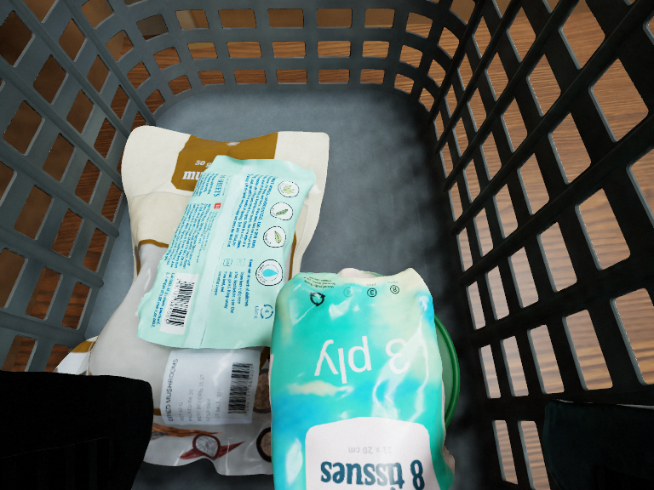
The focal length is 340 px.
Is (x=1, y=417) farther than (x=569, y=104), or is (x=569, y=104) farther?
(x=569, y=104)

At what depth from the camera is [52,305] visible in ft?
0.601

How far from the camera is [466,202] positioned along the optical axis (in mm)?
214

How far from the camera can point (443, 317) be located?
8.65 inches

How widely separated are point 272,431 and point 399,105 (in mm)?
275

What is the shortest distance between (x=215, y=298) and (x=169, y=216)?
0.259 ft

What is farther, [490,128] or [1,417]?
[490,128]

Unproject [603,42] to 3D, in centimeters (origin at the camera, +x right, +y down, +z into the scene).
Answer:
(9.5, -7.0, 11.8)

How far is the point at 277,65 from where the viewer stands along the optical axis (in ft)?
0.909

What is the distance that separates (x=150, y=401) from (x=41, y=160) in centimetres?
17.4

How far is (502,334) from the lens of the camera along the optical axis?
6.67 inches

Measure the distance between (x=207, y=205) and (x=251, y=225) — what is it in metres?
0.036

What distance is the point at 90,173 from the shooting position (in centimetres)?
31.2

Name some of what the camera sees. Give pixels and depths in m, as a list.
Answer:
- grey plastic basket (401, 179): 0.271 m
- small turquoise tissue pack (337, 387): 0.102 m

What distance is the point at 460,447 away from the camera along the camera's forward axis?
188mm

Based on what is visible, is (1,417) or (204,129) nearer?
(1,417)

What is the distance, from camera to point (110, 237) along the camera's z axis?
22.7 centimetres

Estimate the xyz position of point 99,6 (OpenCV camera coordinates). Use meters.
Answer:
(-0.237, -0.248, 0.356)
